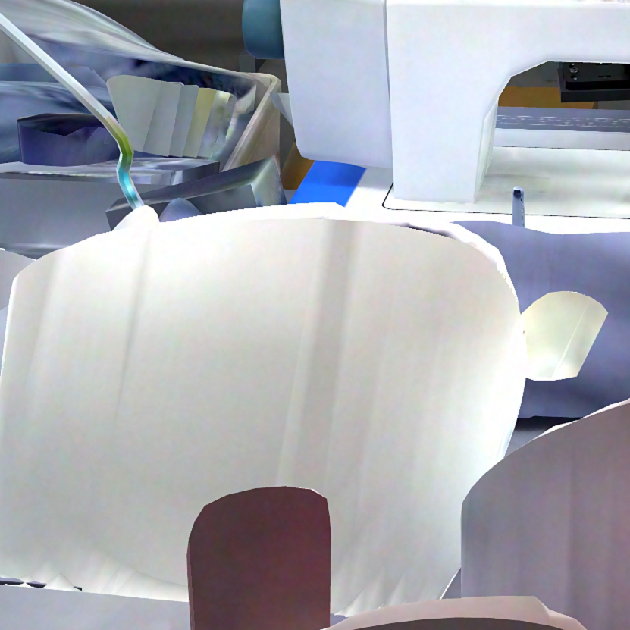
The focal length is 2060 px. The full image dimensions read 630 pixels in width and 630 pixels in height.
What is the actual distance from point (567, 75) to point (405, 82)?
15.04 inches

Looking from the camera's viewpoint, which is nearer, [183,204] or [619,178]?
[183,204]

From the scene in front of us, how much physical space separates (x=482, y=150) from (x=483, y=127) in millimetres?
33

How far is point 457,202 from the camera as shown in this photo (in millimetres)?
2037

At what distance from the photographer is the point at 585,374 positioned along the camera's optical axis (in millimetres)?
1615

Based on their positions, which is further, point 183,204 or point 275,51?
point 275,51

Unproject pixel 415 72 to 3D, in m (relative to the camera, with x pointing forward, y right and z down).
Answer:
(1.988, 0.097, -0.234)

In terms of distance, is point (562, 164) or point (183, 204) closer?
point (183, 204)

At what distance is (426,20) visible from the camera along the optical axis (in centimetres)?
196.3

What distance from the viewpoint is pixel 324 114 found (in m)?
2.040

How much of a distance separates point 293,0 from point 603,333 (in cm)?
56.1

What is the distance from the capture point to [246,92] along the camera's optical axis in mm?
2815

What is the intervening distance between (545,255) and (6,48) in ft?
5.337

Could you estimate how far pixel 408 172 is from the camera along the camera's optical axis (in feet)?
6.676

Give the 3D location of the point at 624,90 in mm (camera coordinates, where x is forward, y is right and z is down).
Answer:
(2294, 345, -250)

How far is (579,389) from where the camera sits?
1.622 m

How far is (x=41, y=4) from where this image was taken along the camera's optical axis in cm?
321.0
